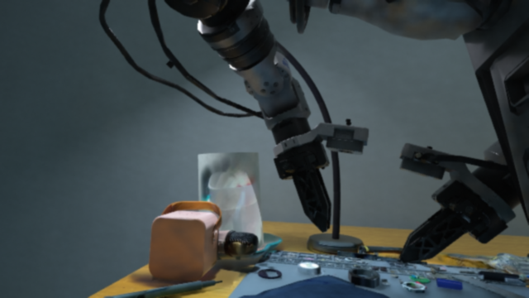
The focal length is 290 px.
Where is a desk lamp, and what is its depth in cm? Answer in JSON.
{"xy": [335, 241], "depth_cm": 55.4}
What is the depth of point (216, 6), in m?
0.23
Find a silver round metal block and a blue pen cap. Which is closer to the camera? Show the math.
Silver round metal block: at (304, 266), depth ≈ 43.3 cm
Blue pen cap: at (445, 282), depth ≈ 38.7 cm
Depths: 38.7 < 43.3
Answer: blue pen cap
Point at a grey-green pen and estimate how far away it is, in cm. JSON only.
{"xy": [159, 290], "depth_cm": 33.5}
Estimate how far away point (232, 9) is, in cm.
26.8
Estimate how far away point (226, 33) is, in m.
0.27
